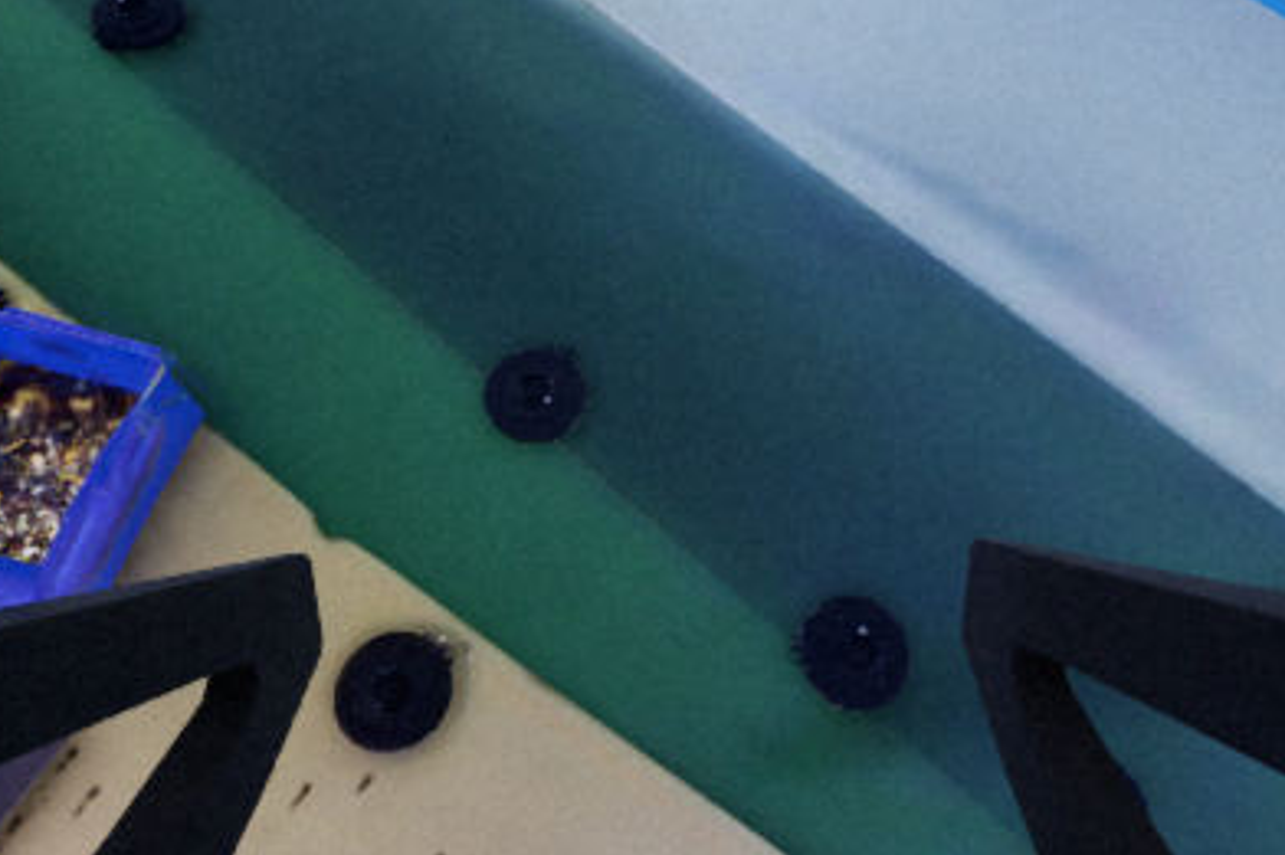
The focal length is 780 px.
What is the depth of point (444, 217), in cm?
46.6
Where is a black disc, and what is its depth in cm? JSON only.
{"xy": [414, 679], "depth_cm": 35.0}
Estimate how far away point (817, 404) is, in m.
0.442
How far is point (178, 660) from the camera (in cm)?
7.3
